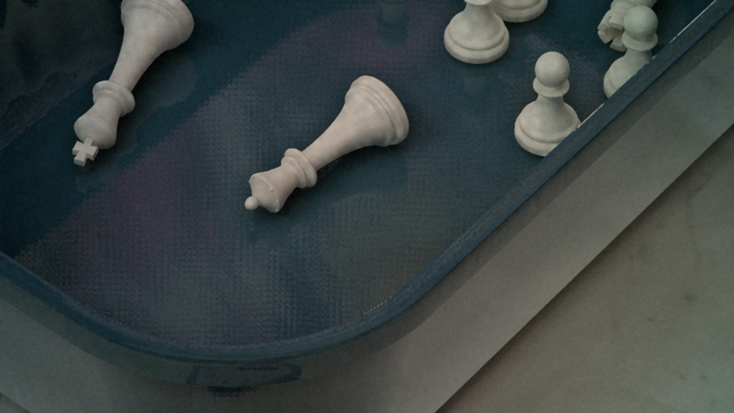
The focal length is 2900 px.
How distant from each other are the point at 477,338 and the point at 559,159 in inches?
1.92

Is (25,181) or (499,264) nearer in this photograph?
(499,264)

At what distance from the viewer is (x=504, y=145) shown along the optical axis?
695mm

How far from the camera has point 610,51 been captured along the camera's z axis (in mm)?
718

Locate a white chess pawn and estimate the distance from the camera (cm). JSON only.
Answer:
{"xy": [484, 40], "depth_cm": 71.2}

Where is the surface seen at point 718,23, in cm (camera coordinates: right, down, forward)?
(7.7, -4.0, 63.3)

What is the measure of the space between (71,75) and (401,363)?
0.499 feet

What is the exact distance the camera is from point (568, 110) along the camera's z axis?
69.2cm

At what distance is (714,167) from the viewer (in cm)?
69.6

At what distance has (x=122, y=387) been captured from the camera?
587 mm

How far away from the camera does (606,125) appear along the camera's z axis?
2.002 ft

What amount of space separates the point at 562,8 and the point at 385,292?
0.349 ft

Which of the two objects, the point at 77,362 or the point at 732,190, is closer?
the point at 77,362

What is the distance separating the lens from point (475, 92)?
2.324 feet

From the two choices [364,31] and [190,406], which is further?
[364,31]

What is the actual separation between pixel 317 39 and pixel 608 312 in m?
0.111

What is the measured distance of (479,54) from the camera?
0.713m

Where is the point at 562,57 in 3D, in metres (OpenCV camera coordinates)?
(0.046, -0.035, 0.680)
